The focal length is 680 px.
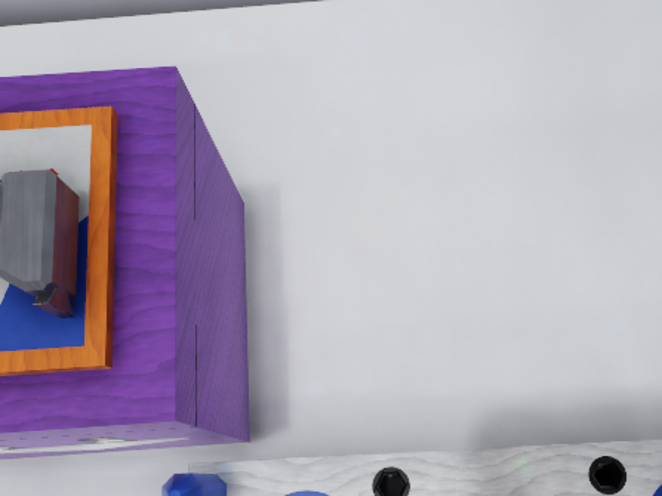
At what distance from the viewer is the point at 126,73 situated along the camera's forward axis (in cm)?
22.6

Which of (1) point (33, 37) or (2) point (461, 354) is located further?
(1) point (33, 37)

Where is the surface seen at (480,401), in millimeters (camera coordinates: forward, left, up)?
(291, -66, -68)

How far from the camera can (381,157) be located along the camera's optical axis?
13.11 inches

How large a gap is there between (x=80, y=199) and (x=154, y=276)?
3.1 cm

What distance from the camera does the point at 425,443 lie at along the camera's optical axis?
11.28 inches

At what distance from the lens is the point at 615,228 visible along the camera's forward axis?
31.3 cm

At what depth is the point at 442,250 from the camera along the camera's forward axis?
1.034 feet

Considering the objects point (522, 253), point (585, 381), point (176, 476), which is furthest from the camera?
point (522, 253)

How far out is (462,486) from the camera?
24.0 cm

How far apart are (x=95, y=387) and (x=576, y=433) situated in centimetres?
19.9

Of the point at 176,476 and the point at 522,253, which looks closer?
the point at 176,476

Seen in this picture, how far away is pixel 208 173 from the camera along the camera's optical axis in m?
0.26

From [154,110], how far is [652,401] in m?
0.23

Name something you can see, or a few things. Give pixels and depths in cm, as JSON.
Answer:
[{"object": "seal", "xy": [33, 221], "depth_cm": 18.6}]

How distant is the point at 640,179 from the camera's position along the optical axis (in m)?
0.32

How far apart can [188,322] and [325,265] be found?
0.374 feet

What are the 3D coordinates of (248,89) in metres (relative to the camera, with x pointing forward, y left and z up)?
(0.350, 0.040, 0.077)
